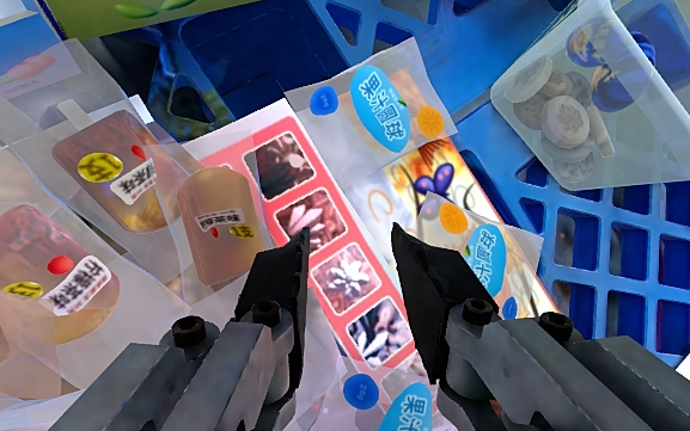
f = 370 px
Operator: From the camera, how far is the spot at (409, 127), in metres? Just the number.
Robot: 0.267
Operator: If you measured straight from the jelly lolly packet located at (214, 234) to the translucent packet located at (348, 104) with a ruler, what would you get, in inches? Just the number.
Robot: 5.3
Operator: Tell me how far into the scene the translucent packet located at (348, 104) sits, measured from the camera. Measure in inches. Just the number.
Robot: 10.0
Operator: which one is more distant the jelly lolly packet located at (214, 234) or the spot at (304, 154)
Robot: spot at (304, 154)
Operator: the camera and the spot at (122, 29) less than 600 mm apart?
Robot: yes
